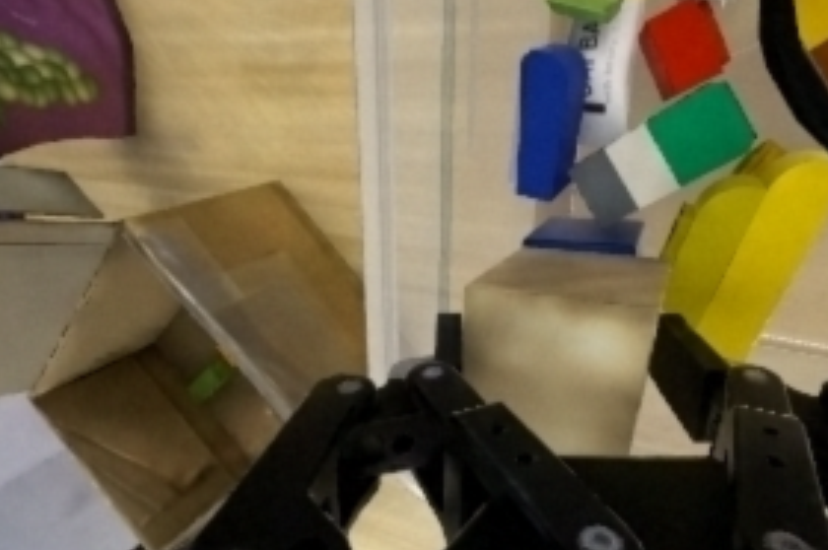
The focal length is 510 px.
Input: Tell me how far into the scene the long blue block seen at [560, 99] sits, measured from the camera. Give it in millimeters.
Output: It's 217 millimeters away.
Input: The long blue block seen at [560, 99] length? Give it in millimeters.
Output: Roughly 68 millimeters at its longest.
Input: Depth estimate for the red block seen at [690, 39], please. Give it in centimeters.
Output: Around 20.2 centimeters.
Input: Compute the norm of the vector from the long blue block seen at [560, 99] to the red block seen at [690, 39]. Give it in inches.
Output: Looks like 2.1 inches.
